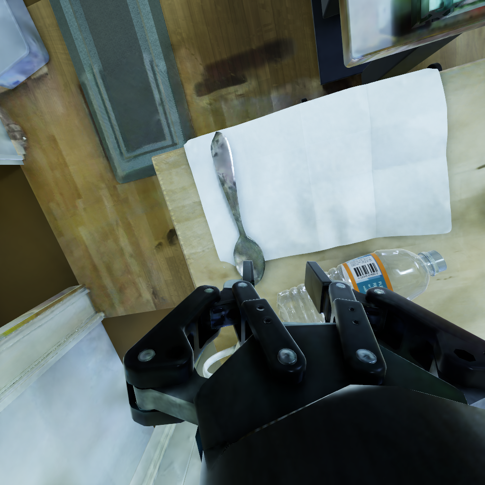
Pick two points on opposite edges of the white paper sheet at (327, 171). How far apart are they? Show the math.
Actual span ≈ 17.4 cm
Endpoints: (309, 100), (346, 244)
Span in pixels = √((346 - 309)² + (244 - 100)²) = 149 px
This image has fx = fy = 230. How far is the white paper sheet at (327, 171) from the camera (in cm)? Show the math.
Distance from the camera = focal length × actual span / span in pixels = 230 × 17.4 / 149 = 26.9 cm
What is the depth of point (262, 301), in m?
0.103
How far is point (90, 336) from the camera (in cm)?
149.4
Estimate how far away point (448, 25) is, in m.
0.286
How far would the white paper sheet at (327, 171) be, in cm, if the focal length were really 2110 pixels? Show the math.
Distance from the camera = focal length × actual span / span in pixels = 2110 × 17.4 / 149 = 246.4 cm
